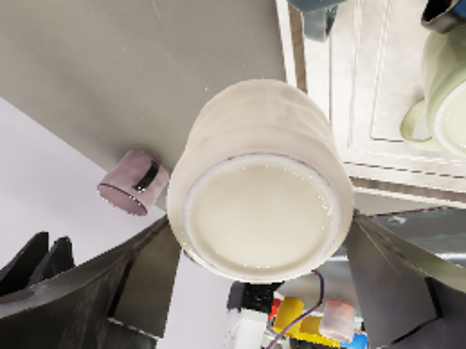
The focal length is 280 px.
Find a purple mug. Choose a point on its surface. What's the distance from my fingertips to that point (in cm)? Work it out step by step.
Where the fingertips would meet: pixel (262, 202), depth ≈ 13.6 cm
Purple mug: pixel (135, 187), depth ≈ 43.6 cm
Ahead = object depth - fingertip depth = 43.6 - 13.6 = 30.0 cm
Right of the fingertips ≈ -21.1 cm
Down from the fingertips ≈ -1.2 cm
Total distance = √(ahead² + right² + down²) = √(30.0² + (-21.1)² + (-1.2)²) = 36.7 cm
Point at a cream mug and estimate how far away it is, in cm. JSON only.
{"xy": [265, 162], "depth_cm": 10.6}
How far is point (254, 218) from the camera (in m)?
0.122
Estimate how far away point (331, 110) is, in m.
0.303
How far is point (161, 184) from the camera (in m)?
0.503
